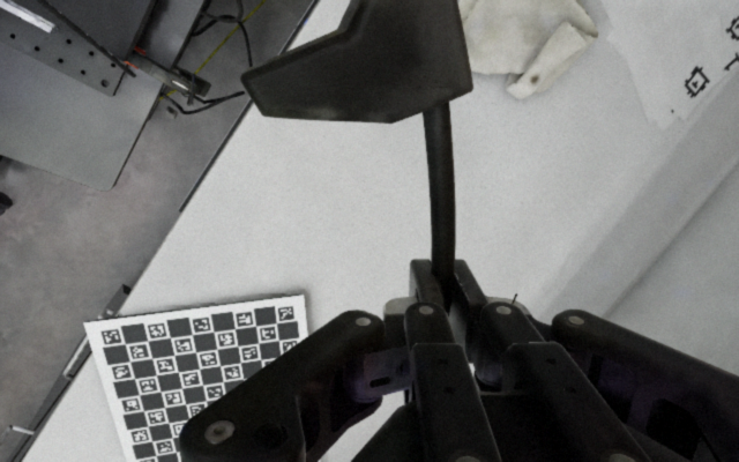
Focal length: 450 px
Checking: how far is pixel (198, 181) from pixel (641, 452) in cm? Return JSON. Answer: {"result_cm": 65.7}
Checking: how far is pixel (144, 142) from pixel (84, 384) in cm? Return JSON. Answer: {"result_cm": 88.9}
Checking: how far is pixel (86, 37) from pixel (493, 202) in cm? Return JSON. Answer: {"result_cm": 57.7}
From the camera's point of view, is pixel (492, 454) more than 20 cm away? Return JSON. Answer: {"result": false}
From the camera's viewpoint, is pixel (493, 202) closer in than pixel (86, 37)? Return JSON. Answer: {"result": false}
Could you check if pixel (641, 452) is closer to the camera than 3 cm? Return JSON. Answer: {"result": false}
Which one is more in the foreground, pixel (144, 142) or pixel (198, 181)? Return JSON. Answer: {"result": "pixel (198, 181)"}
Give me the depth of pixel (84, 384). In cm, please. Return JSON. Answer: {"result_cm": 64.7}
